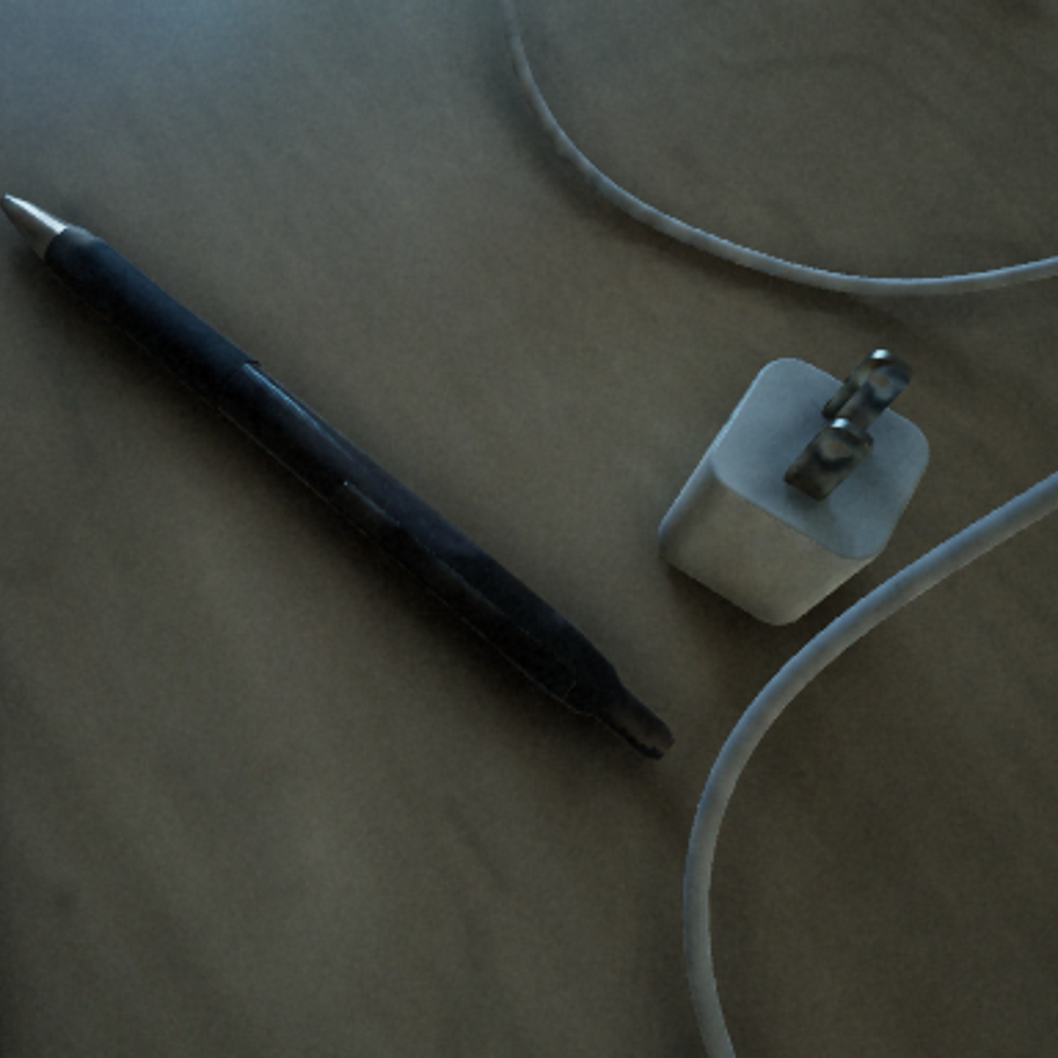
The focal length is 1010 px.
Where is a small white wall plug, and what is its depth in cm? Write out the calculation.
Position in the image: (825, 478)
Edge pixels: (727, 423), (892, 531)
Size in pixels = √((892 − 727)² + (531 − 423)²) = 197 px
Actual size ≈ 2.6 cm
Distance = focal length × actual size / size in pixels = 1010 × 2.6 / 197 = 13.3 cm
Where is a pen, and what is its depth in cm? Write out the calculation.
Position in the image: (279, 428)
Edge pixels: (4, 195), (668, 749)
Size in pixels = √((668 − 4)² + (749 − 195)²) = 865 px
Actual size ≈ 14.4 cm
Distance = focal length × actual size / size in pixels = 1010 × 14.4 / 865 = 16.8 cm
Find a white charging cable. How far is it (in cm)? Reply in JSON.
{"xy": [717, 797], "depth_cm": 11.7}
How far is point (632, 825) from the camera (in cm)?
14.8
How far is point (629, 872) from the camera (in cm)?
14.5
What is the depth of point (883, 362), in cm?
13.0
